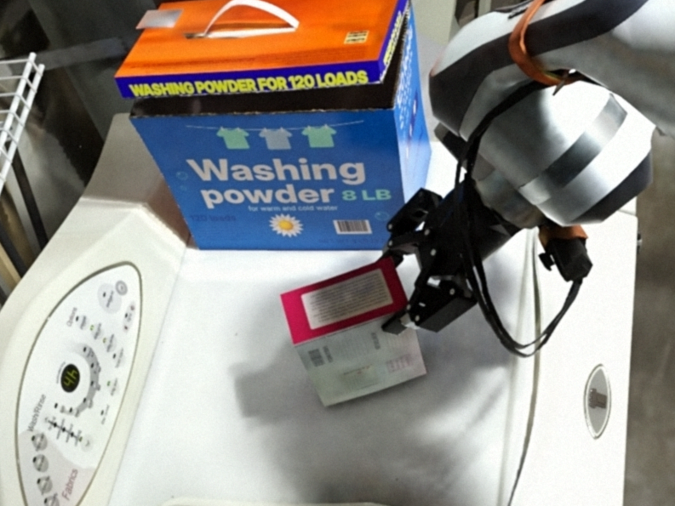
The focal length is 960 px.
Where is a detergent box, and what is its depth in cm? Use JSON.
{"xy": [325, 162], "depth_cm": 105.5}
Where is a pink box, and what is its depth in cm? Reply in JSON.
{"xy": [335, 358], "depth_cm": 99.0}
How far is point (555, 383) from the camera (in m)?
1.065
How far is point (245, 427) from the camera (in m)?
1.104
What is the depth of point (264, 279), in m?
1.208
